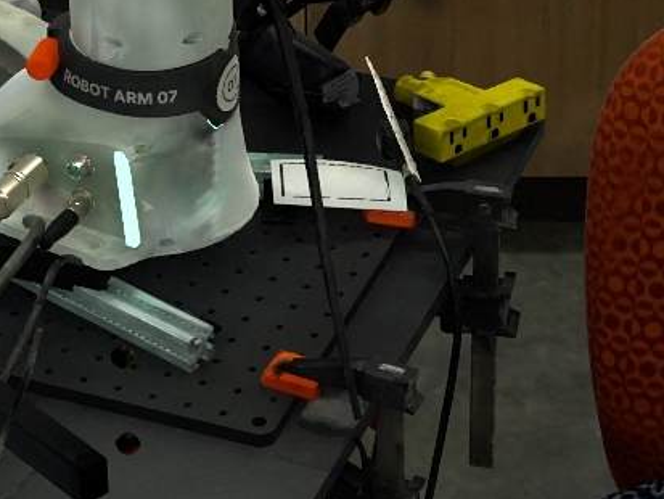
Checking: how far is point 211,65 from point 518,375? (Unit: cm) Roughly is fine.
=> 132
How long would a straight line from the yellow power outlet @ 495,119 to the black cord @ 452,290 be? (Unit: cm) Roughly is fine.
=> 18
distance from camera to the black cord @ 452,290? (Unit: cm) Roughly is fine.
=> 204
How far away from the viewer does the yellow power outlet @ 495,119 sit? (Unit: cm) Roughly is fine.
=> 215
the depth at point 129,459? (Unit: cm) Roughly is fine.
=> 188
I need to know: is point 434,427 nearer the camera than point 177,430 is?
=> No.
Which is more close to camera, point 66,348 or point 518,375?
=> point 66,348
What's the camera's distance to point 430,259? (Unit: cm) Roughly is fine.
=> 206
